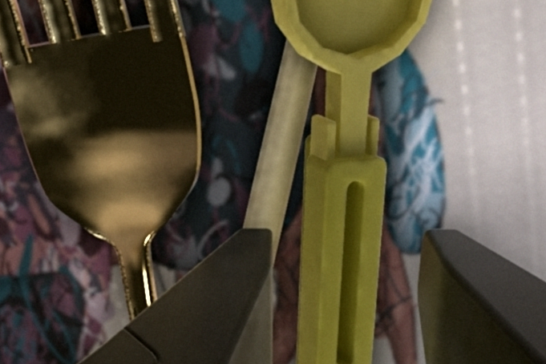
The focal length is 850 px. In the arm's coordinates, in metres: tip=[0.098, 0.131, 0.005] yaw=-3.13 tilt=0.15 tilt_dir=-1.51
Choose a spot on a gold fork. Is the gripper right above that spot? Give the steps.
Gold fork: at (102, 118)
Spot straight below the gripper: (342, 249)
Error right in the image ≈ -0.034 m
Error up in the image ≈ 0.016 m
Image right, in the arm's axes = (cos(yaw), sin(yaw)) = (cos(-3.13), sin(-3.13)) = (-1.000, -0.012)
Image up, in the arm's axes = (-sin(yaw), cos(yaw)) = (0.012, -1.000)
Move = error right × image right + error up × image up = -0.034 × (-1.000, -0.012) + 0.016 × (0.012, -1.000) = (0.034, -0.016) m
New position = tip + move = (0.098, 0.131) + (0.034, -0.016) = (0.132, 0.115) m
Distance to move = √(0.034² + (-0.016)²) = 0.038 m
Lined up (within 0.02 m)? 0.038 ≥ 0.02, so no
